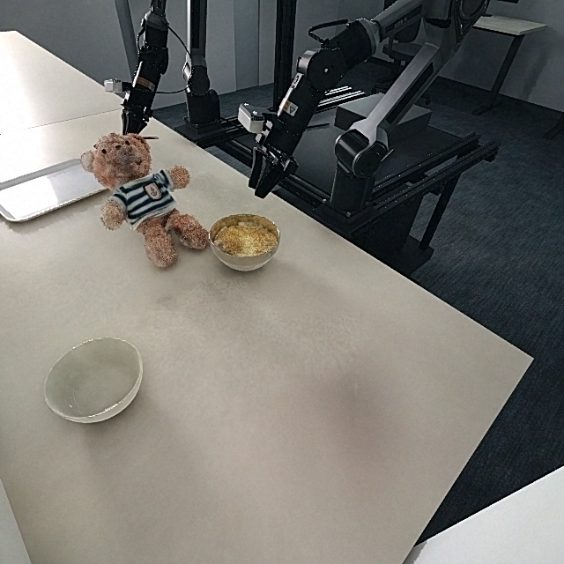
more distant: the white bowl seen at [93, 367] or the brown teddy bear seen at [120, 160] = brown teddy bear
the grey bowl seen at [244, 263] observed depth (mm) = 652
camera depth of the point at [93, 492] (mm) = 426
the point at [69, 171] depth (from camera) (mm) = 938
